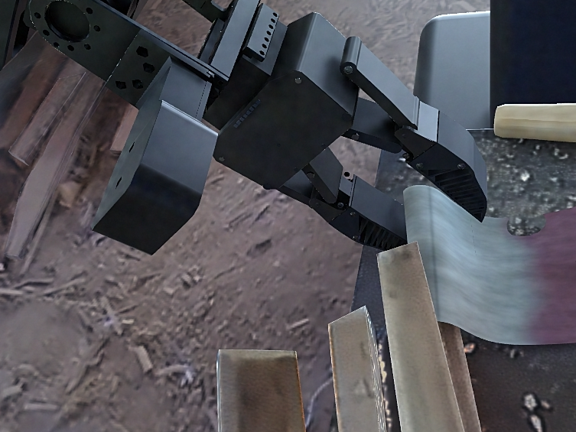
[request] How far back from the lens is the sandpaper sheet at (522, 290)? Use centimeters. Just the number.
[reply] 38.6
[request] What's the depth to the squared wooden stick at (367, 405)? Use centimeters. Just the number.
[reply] 33.9
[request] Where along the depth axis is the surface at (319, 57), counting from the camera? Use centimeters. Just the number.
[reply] 30.9
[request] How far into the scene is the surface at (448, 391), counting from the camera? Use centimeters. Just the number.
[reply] 30.1
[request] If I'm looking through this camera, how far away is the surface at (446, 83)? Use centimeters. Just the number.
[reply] 119.1
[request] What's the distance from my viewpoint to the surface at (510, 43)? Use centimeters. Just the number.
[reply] 87.4
